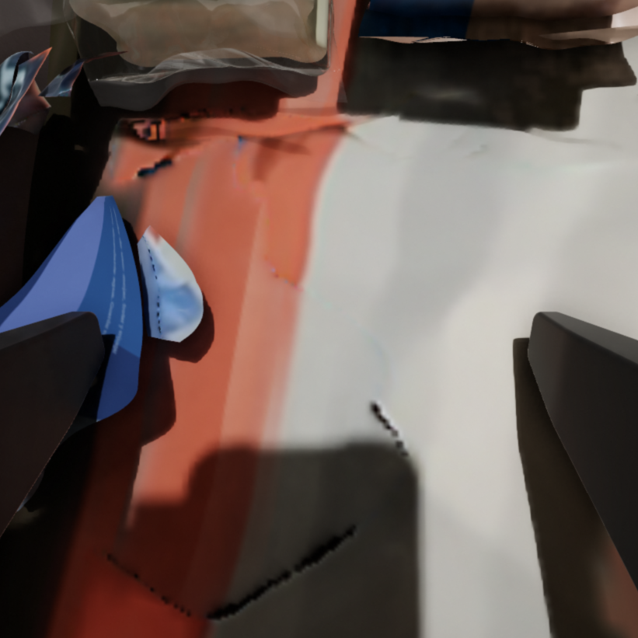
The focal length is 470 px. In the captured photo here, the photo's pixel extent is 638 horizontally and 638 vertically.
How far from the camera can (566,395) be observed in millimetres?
78

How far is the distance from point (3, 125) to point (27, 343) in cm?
5.2

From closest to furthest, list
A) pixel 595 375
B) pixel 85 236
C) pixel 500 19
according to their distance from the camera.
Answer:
pixel 595 375 → pixel 500 19 → pixel 85 236

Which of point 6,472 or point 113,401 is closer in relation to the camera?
point 6,472

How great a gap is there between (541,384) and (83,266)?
4.19 inches

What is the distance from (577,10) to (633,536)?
101 millimetres

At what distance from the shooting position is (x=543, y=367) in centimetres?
8.6

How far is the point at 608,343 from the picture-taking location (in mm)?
70

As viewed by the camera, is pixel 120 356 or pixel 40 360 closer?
pixel 40 360

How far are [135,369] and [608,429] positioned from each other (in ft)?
0.280

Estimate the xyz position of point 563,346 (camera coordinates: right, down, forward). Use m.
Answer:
(0.042, 0.005, 0.078)

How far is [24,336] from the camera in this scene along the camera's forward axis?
7.8cm

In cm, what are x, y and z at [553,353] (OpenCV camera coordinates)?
(4.2, 0.6, 8.2)

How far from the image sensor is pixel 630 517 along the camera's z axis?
2.56 inches

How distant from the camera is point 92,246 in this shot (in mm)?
118

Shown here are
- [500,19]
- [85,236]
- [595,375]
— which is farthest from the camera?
[85,236]

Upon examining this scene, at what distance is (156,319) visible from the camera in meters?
0.112

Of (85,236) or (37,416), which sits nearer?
(37,416)

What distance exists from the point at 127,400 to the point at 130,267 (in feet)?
0.104

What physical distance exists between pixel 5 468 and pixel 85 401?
0.083 feet

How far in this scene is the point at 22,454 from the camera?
3.07 inches

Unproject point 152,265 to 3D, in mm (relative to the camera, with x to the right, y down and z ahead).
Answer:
(-40, -14, 117)

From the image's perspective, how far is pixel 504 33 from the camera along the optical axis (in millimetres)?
94
